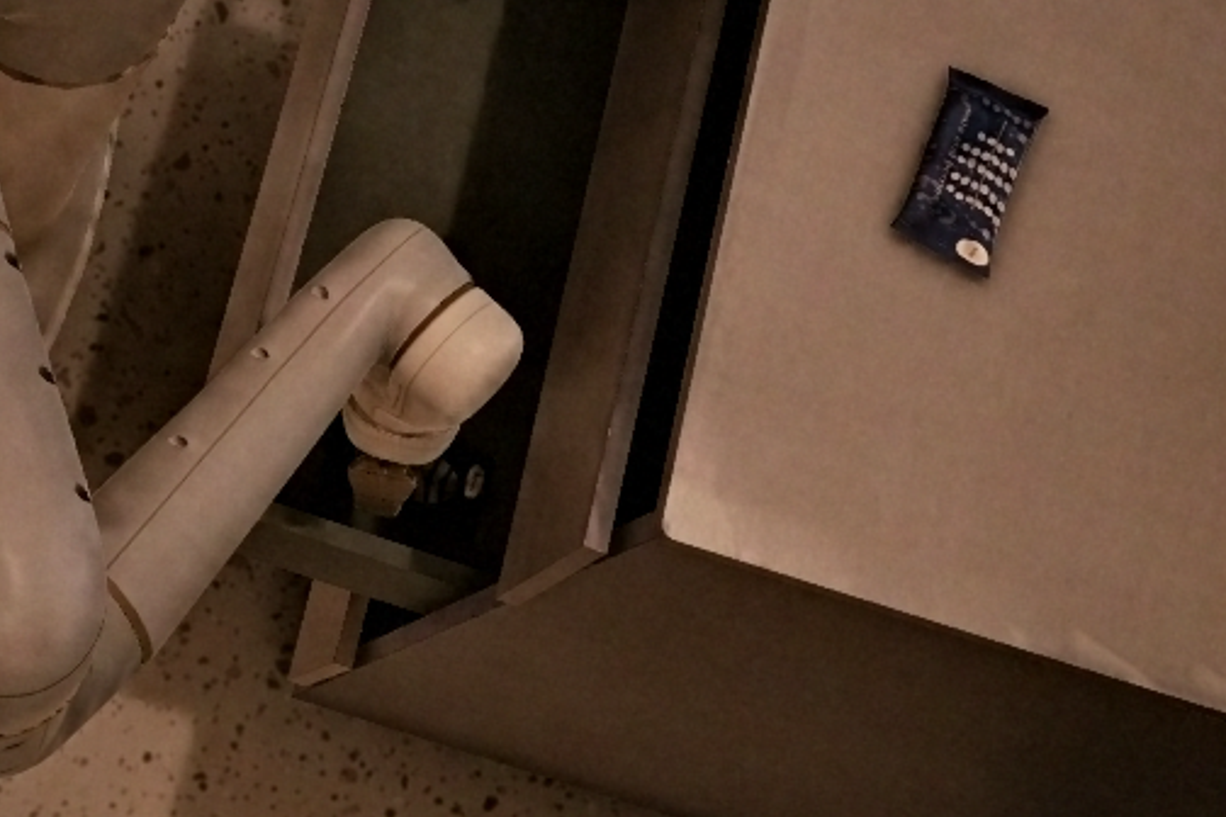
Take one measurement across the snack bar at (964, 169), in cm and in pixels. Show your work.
Physical size ≈ 5.7 cm
Opposite edges: (924, 155), (1011, 187)
Apparent size = sqrt((1011 - 924)^2 + (187 - 155)^2) = 93 px
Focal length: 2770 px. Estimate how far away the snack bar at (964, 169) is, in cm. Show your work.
Distance from the camera = focal length * physical size / apparent size = 2770 * 5.7 / 93 = 169.8 cm
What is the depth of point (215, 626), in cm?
228.9
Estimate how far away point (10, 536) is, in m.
1.326
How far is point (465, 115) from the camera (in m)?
2.099
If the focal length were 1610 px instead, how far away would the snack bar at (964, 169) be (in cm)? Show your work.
Distance from the camera = focal length * physical size / apparent size = 1610 * 5.7 / 93 = 98.7 cm
